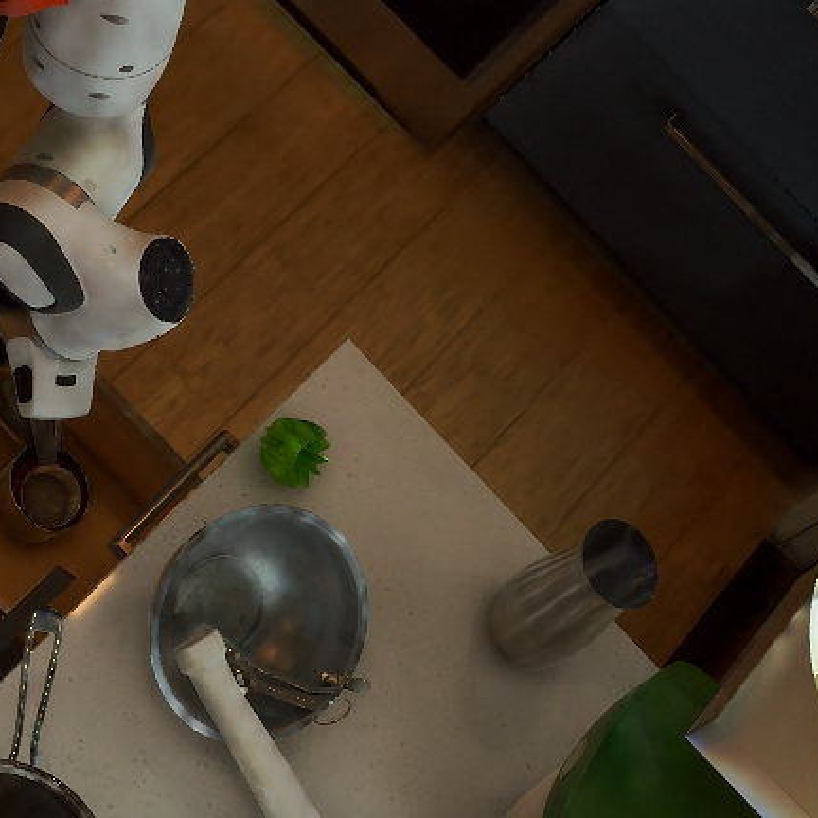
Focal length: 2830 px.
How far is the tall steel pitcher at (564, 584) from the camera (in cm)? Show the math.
Physical size ≈ 8.2 cm
Endpoints: (545, 555), (599, 636)
Apparent size = √((599 − 545)² + (636 − 555)²) = 97 px
Depth = focal length × physical size ÷ apparent size = 2830 × 8.2 ÷ 97 = 239.2 cm
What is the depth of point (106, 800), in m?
2.251
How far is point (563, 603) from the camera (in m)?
2.392
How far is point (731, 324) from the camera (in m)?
3.819
